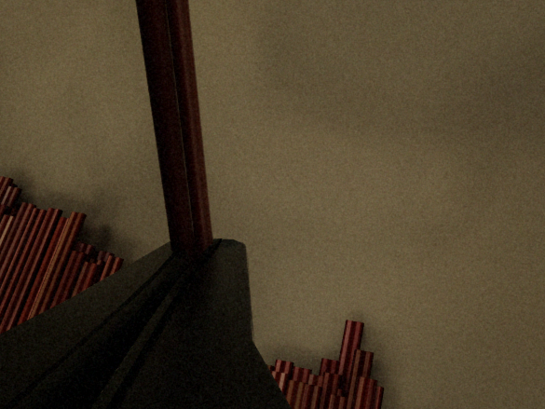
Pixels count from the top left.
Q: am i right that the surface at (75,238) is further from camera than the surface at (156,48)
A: yep
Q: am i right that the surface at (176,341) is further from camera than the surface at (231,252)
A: nope
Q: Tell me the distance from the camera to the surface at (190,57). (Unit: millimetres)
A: 68 millimeters
